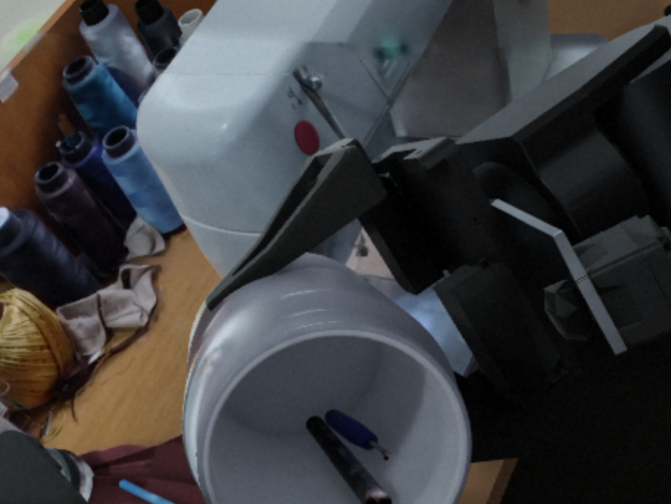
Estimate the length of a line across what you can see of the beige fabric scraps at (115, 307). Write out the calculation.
True size ≈ 9.6 cm
Endpoints: (70, 338), (151, 284)
Size in the image = sqrt((151 - 70)^2 + (338 - 284)^2) = 97 px
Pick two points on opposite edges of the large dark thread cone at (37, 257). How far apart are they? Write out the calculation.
True size ≈ 6.3 cm
Endpoints: (11, 284), (57, 238)
Size in the image = sqrt((57 - 11)^2 + (284 - 238)^2) = 65 px
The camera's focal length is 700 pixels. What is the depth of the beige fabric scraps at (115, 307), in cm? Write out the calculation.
Distance from the camera = focal length * true size / size in the image = 700 * 9.6 / 97 = 69.3 cm
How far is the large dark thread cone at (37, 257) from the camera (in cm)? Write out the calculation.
Distance from the camera = focal length * true size / size in the image = 700 * 6.3 / 65 = 67.8 cm
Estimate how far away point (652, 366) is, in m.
1.21
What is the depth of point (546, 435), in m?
0.26
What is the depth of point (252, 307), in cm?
21.8
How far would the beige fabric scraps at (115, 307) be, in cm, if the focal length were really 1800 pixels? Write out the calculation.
Distance from the camera = focal length * true size / size in the image = 1800 * 9.6 / 97 = 178.1 cm
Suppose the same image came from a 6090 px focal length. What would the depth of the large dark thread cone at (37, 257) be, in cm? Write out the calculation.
Distance from the camera = focal length * true size / size in the image = 6090 * 6.3 / 65 = 590.3 cm
